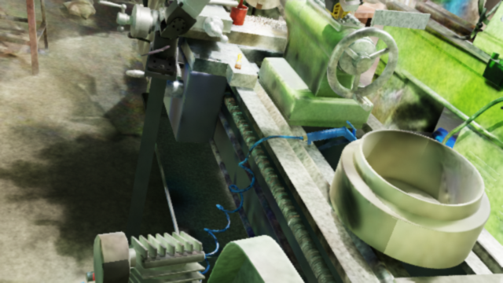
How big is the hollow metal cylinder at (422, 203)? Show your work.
Actual size ≈ 30.8 cm
Edge pixels: (338, 161), (480, 232)
Size in pixels = √((480 - 338)² + (232 - 161)²) = 159 px
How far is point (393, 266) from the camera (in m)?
1.03
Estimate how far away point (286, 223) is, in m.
1.32
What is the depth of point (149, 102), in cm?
145.3
